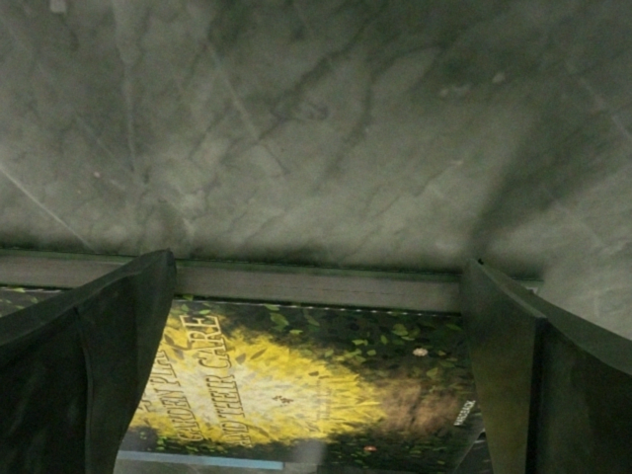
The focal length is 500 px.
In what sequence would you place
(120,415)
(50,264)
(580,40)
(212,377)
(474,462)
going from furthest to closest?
(474,462), (212,377), (50,264), (120,415), (580,40)

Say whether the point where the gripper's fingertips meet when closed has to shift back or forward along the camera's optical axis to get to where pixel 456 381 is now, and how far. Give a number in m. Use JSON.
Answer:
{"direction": "forward", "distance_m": 0.037}

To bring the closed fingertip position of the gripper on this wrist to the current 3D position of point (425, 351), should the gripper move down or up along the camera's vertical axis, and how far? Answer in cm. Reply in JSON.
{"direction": "down", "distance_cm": 3.4}

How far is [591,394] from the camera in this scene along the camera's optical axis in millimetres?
83

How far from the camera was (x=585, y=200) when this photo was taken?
0.135 meters

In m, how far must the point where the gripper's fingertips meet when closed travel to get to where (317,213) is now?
0.012

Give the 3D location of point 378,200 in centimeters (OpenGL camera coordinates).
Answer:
(1.8, 1.0, -14.1)

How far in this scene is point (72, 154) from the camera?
0.136 m

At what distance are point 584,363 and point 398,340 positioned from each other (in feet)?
0.267

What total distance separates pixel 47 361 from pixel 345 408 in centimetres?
14.0

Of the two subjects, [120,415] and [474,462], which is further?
[474,462]

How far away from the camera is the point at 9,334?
3.36 inches

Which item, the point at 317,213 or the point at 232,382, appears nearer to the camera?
the point at 317,213

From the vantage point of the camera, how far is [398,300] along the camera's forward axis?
0.157 m

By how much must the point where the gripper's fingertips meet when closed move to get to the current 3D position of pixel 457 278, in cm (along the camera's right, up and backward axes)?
(4.6, -0.9, -1.5)

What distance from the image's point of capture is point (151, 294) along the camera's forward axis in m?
0.134

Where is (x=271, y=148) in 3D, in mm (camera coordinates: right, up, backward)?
(-12, 23, -130)

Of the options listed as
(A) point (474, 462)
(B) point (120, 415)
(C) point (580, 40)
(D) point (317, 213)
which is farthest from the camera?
(A) point (474, 462)

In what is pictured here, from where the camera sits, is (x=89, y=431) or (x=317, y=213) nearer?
(x=89, y=431)

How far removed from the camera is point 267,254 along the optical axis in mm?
162

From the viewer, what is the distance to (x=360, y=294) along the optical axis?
159mm

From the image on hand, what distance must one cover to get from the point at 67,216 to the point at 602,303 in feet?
0.586

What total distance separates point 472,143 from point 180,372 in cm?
13.9

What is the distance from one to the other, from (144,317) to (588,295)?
0.464 feet

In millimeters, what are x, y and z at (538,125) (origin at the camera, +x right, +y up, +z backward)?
(53, 27, -119)

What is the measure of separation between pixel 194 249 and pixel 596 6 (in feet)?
0.412

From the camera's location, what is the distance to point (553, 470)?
97mm
